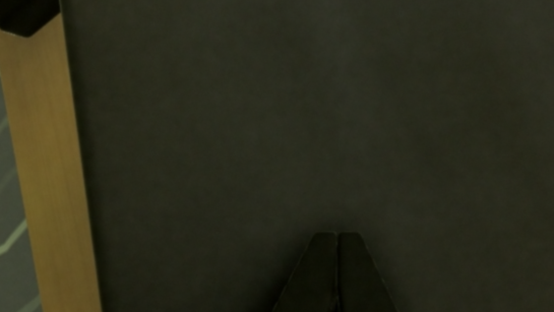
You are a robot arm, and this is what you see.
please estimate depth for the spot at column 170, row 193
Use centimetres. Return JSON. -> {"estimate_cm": 11.7}
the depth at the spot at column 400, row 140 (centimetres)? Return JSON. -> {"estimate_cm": 13.8}
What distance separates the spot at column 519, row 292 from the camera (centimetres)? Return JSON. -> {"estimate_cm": 13.3}
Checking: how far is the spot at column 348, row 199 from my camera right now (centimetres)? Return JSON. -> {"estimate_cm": 12.8}
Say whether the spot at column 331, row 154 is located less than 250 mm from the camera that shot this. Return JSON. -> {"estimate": true}
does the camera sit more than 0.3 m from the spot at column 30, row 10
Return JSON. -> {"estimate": true}
